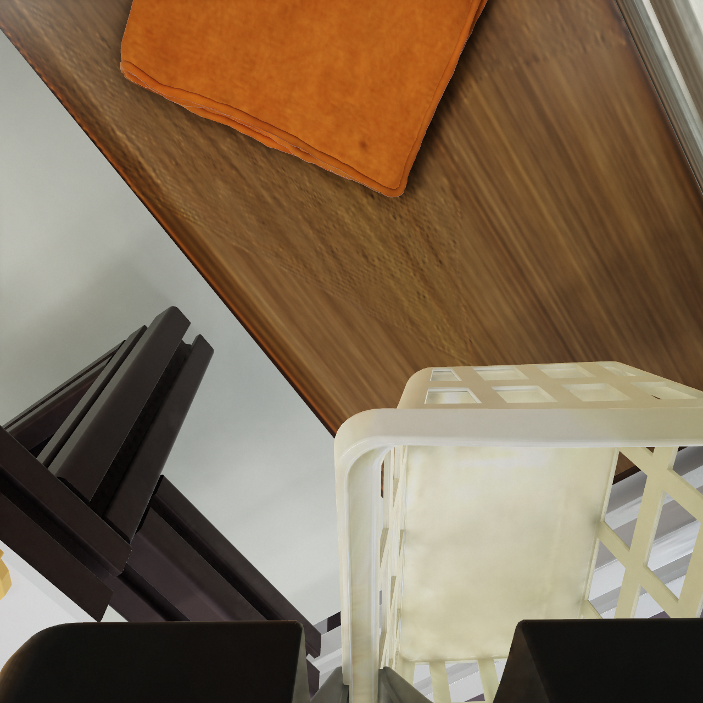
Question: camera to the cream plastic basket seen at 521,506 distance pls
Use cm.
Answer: 19.0 centimeters or so.

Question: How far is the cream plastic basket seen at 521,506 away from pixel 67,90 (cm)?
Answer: Roughly 20.2 centimeters in a straight line.

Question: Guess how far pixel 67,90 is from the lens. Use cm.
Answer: I'd estimate 22.1 centimeters.

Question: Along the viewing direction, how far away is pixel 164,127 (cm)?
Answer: Around 22.6 centimeters.

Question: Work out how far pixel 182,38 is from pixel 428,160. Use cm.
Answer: I'd say 9.1 centimeters.

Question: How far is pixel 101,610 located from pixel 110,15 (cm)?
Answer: Close to 19.8 centimeters.

